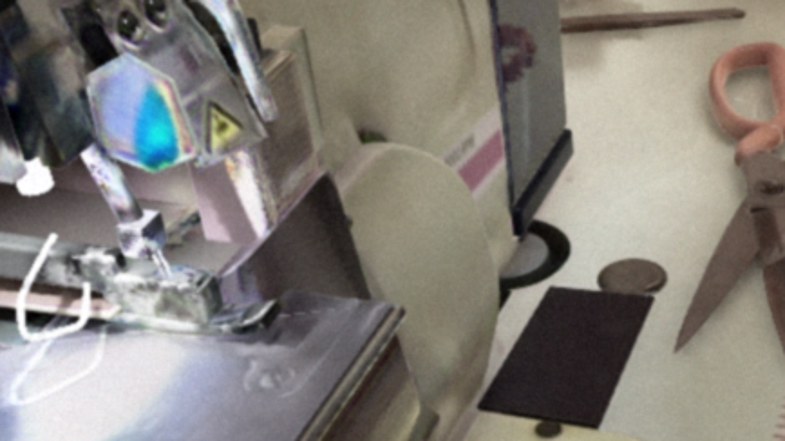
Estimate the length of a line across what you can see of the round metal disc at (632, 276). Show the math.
Real span: about 2.6 cm
Opposite edges: (598, 273), (667, 279)
Apparent span = sqrt((667 - 598)^2 + (279 - 273)^2) = 69 px
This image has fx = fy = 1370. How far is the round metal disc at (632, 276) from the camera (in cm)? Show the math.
Distance = focal length * real span / apparent span = 1370 * 2.6 / 69 = 51.6 cm
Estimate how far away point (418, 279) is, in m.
0.40
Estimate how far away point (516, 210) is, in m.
0.53
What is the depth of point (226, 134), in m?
0.29
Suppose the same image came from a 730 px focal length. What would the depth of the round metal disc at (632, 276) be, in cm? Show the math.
Distance = focal length * real span / apparent span = 730 * 2.6 / 69 = 27.5 cm
